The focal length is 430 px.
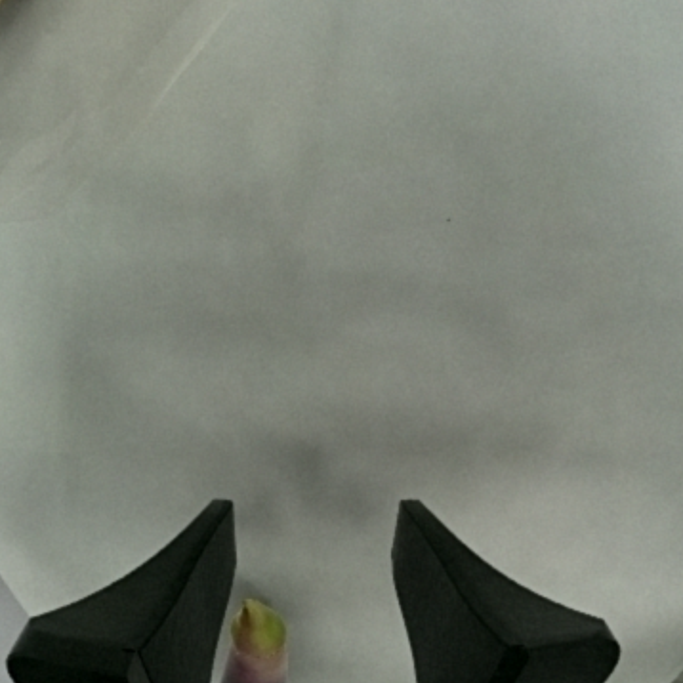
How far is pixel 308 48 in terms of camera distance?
118 millimetres

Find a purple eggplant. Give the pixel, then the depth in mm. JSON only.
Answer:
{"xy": [266, 630], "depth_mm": 168}

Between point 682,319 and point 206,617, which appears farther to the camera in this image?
point 682,319

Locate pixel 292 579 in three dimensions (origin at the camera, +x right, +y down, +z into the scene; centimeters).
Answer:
(-2.4, 11.8, 19.2)

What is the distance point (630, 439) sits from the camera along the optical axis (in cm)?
13.7

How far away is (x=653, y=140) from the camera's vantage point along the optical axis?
105 millimetres

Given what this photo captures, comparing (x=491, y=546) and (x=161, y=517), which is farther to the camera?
(x=161, y=517)

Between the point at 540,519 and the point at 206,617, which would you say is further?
the point at 540,519

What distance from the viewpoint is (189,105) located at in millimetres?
129

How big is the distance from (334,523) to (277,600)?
7.2 cm

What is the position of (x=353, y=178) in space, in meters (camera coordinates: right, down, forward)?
(0.004, -0.051, 0.130)

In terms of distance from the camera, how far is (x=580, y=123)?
110mm

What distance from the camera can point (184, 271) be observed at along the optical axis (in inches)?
5.90

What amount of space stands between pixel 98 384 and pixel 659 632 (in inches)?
12.98

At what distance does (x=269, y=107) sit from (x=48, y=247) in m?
0.110

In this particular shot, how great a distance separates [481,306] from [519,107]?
6.5 cm

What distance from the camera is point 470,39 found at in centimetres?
10.8

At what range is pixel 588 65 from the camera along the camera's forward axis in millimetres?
103
